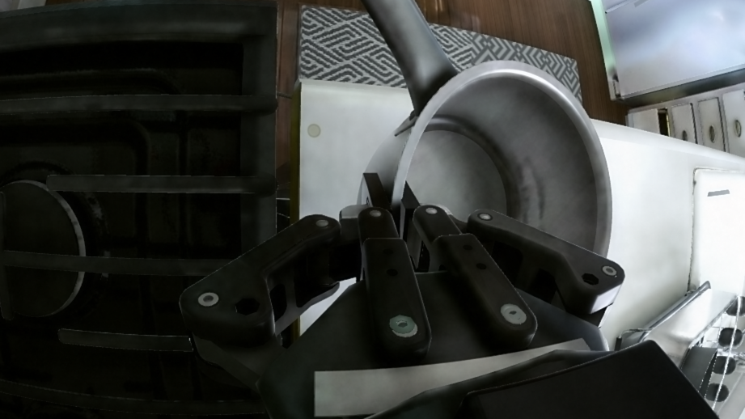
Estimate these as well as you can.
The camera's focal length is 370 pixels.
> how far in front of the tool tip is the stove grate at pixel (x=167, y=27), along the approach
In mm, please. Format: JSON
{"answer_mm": 80}
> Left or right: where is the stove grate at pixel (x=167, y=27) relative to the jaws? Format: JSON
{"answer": "left"}
